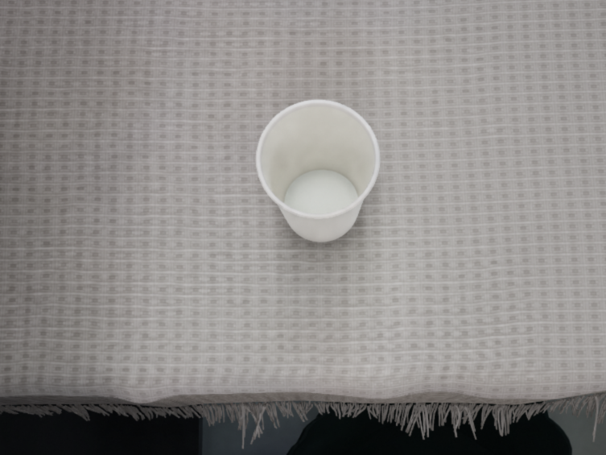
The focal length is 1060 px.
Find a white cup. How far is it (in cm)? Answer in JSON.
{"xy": [324, 147], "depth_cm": 69.6}
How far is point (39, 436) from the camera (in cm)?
123.3
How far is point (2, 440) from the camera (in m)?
1.231
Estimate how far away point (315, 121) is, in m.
0.659
